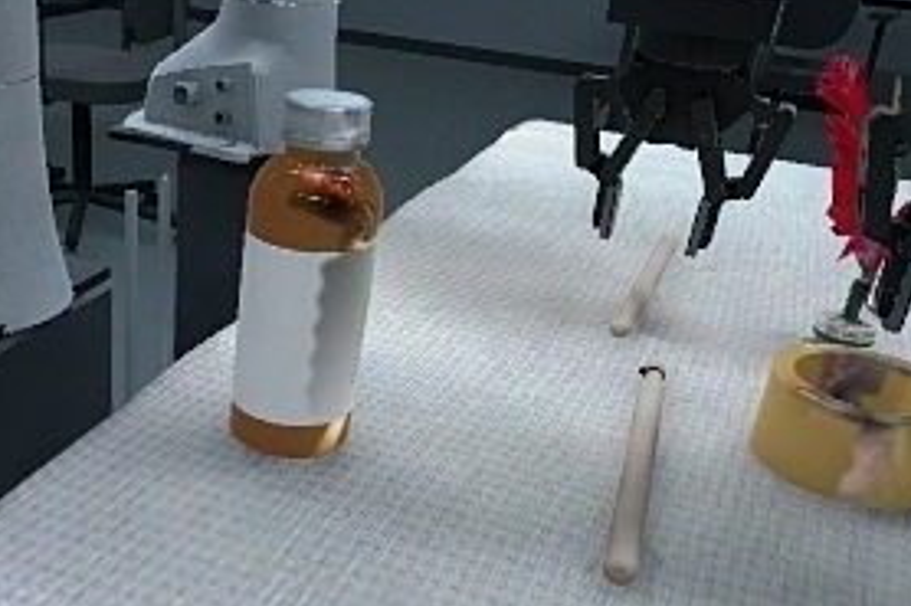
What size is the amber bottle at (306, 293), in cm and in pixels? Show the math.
Real size ≈ 14.9 cm
Edge pixels: (290, 457), (321, 150)
Size in pixels = √((321 − 290)² + (457 − 150)²) = 309 px
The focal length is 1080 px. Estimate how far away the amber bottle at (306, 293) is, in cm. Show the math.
Distance = focal length × real size ÷ size in pixels = 1080 × 14.9 ÷ 309 = 52.1 cm
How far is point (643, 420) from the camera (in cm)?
57.9
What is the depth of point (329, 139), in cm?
47.4
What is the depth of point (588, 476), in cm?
55.2
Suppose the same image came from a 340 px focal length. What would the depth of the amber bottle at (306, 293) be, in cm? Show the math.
Distance = focal length × real size ÷ size in pixels = 340 × 14.9 ÷ 309 = 16.4 cm
